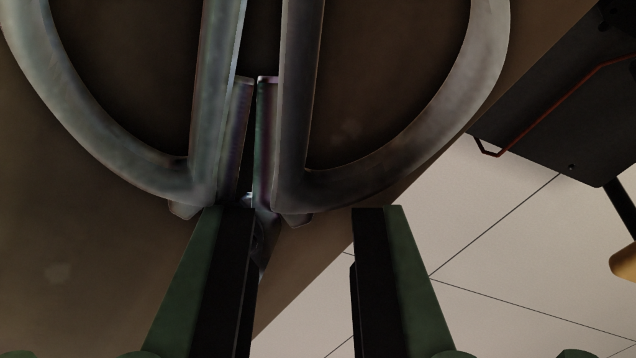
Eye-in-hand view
Q: need distance point <125, 144> to point <82, 125>
Use inches.
A: 0.4 in
Q: Estimate depth: point <630, 254>.
A) 14.3 in B) 27.7 in C) 7.4 in
A: B)
Q: Can you tell me whether point <608, 107> or point <420, 280> is closer to the camera?
A) point <420, 280> B) point <608, 107>
A: A)
Q: dist point <563, 78> to point <630, 254>?
A) 9.3 in B) 31.4 in C) 17.1 in
A: A)
Q: Let me know the depth of point <563, 78>.
A) 24.0 in B) 14.8 in
A: A)
Q: Which is closest to the camera between point <600, 23> and point <82, 125>?
A) point <600, 23> B) point <82, 125>
A: B)
Q: From the camera, how far is point <125, 144>?
A) 8.6 in B) 3.1 in C) 5.2 in
A: C)
